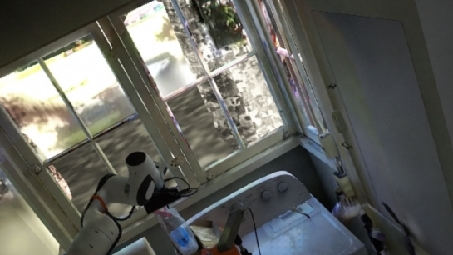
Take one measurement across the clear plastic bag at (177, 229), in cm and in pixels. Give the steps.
Physical span: about 8.8 cm
Opposite edges: (168, 236), (186, 223)
Span in the image = sqrt((186 - 168)^2 + (236 - 223)^2) = 22 px
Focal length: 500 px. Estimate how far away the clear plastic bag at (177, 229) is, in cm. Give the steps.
Depth = focal length * physical span / span in the image = 500 * 8.8 / 22 = 200.0 cm
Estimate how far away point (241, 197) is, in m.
2.376
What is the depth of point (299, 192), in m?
2.401
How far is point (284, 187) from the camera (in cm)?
237.8
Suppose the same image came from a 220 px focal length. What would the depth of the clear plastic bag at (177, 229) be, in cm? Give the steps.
Depth = focal length * physical span / span in the image = 220 * 8.8 / 22 = 88.0 cm
